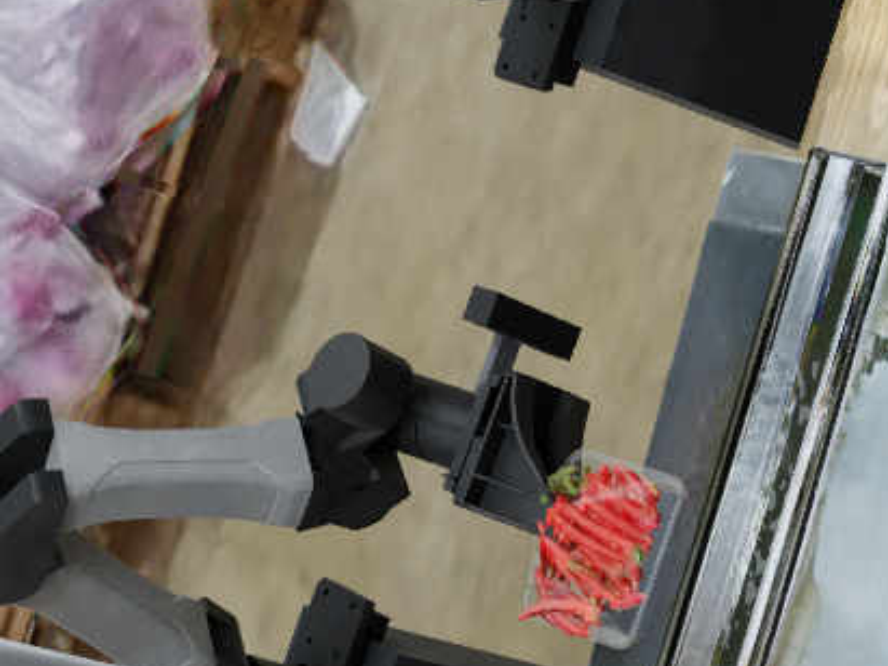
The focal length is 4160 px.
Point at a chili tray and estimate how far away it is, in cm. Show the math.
Location: (567, 580)
Edge pixels: (573, 635), (627, 460)
Size in the image = √((627 − 573)² + (635 − 460)²) = 183 px
True size ≈ 12.3 cm
Distance = focal length × true size / size in the image = 4160 × 12.3 / 183 = 279.6 cm
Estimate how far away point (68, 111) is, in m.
4.559
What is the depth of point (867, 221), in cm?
264.0
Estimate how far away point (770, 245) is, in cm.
276.1
